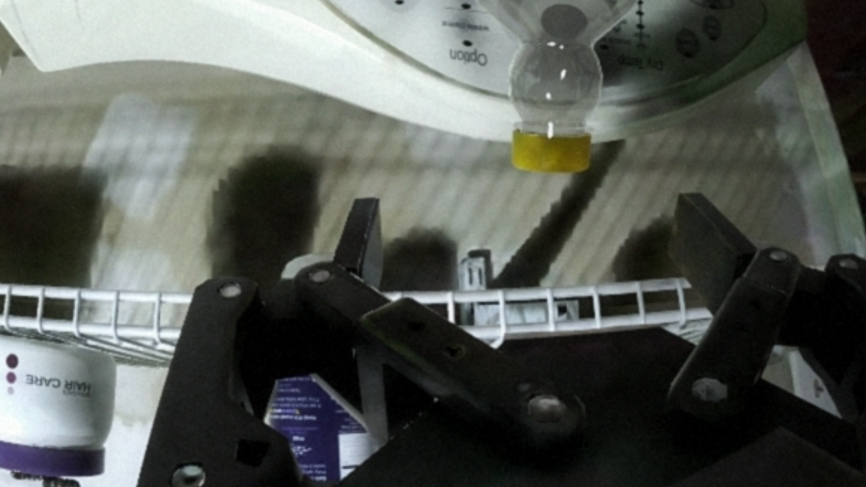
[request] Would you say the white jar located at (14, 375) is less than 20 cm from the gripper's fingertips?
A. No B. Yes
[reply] A.
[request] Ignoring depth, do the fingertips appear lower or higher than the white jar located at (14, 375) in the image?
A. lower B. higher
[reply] B.
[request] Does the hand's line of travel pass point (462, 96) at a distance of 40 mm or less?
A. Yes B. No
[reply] A.
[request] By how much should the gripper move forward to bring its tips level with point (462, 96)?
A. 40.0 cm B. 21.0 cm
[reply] B.
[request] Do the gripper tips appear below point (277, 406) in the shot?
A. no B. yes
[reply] A.
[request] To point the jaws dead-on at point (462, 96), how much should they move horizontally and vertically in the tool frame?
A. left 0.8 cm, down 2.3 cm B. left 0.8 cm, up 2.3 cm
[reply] A.
